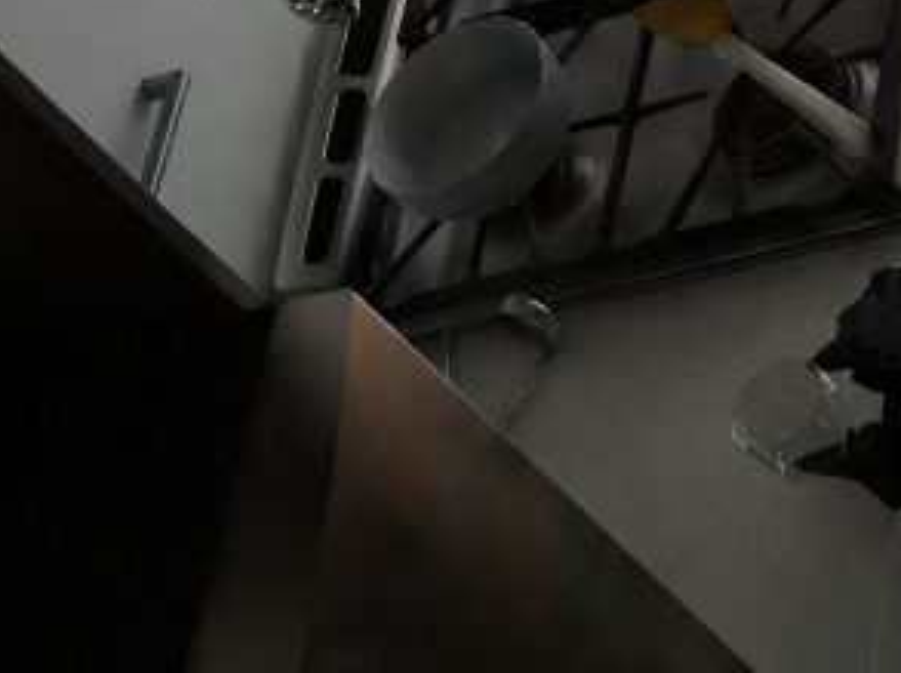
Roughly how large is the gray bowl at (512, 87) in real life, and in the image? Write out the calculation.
Physical size ~ 18.3 cm
Edges: (393, 197), (545, 46)
Apparent size = sqrt((545 - 393)**2 + (197 - 46)**2) = 214 px
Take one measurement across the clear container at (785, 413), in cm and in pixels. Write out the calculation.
Physical size ~ 8.2 cm
Edges: (765, 465), (823, 370)
Apparent size = sqrt((823 - 765)**2 + (465 - 370)**2) = 111 px
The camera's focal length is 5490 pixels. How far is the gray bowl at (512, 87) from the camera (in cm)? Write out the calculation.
Distance = focal length * physical size / apparent size = 5490 * 18.3 / 214 = 469.5 cm
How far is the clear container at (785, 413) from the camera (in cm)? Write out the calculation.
Distance = focal length * physical size / apparent size = 5490 * 8.2 / 111 = 405.6 cm
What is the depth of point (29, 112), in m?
3.073
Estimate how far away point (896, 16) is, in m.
4.301
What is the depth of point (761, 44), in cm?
449.1
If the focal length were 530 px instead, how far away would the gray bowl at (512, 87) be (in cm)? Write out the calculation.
Distance = focal length * physical size / apparent size = 530 * 18.3 / 214 = 45.3 cm
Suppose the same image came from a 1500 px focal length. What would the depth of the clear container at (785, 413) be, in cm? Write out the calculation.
Distance = focal length * physical size / apparent size = 1500 * 8.2 / 111 = 110.8 cm
